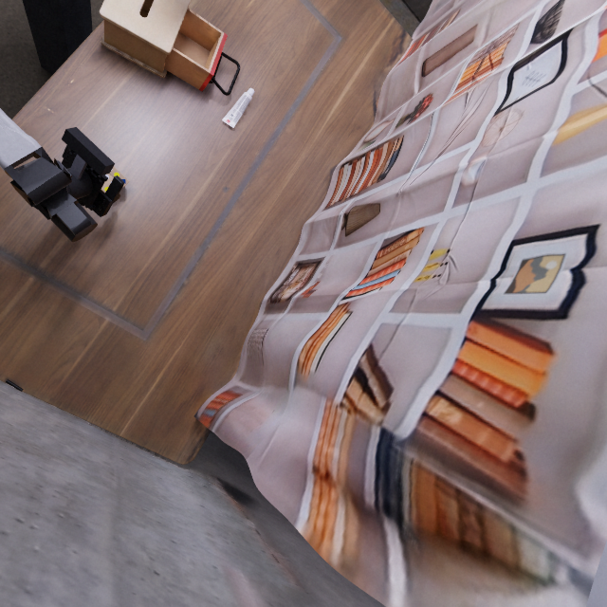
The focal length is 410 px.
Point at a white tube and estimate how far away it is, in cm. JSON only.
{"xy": [241, 105], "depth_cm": 106.9}
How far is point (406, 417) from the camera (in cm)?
40.9
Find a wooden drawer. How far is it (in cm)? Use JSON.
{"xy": [192, 66], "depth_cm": 96.1}
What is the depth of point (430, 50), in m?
1.086
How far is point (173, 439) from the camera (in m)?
0.994
